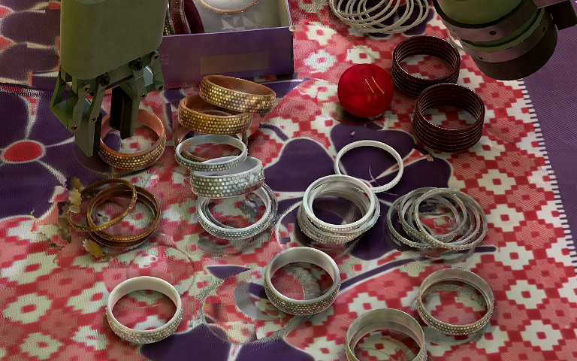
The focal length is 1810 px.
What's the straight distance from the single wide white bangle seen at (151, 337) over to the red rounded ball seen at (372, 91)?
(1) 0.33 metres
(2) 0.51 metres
(1)
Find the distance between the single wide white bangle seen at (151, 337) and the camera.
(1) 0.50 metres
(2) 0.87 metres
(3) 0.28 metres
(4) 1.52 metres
(4)
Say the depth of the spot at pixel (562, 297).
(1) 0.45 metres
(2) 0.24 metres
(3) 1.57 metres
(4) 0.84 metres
(3)
